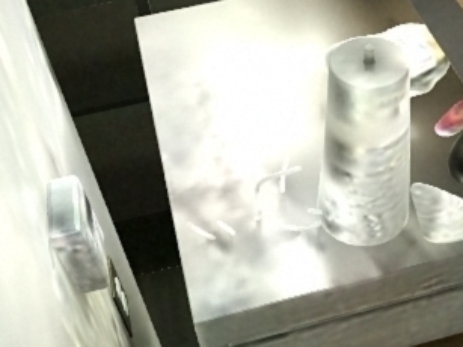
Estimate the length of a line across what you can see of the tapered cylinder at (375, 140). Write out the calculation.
Real span: about 7.2 cm
Edge pixels: (324, 138), (410, 143)
Span in the image = sqrt((410 - 324)^2 + (143 - 138)^2) = 86 px
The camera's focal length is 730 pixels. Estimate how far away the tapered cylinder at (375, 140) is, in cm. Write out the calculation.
Distance from the camera = focal length * real span / span in the image = 730 * 7.2 / 86 = 61.1 cm
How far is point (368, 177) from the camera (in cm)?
61.4
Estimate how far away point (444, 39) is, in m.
0.657
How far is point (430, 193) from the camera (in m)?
0.600
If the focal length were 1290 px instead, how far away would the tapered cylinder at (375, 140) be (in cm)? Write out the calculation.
Distance from the camera = focal length * real span / span in the image = 1290 * 7.2 / 86 = 108.0 cm
